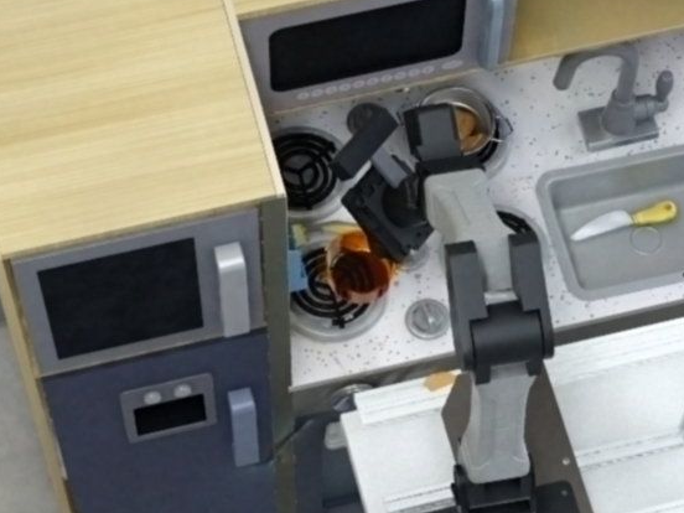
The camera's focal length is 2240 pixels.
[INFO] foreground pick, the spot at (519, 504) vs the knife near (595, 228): spot at (519, 504)
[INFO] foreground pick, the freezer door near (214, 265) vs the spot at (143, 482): freezer door near (214, 265)
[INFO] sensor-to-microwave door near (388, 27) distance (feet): 8.1
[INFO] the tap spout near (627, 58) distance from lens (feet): 8.7
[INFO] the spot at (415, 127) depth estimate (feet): 8.0
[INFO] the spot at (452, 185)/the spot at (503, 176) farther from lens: spot at (503, 176)
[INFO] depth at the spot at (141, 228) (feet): 7.3
